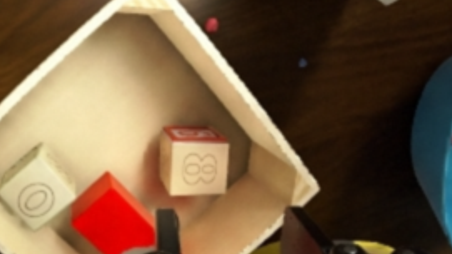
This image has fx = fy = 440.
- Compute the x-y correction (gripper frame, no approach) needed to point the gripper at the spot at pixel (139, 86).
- 34 millimeters left, 43 millimeters up
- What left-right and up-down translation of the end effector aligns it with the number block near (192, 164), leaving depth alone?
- 7 millimeters left, 7 millimeters up
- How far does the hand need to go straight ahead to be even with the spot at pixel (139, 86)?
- 85 millimeters
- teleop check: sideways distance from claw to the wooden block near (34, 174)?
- 86 millimeters left
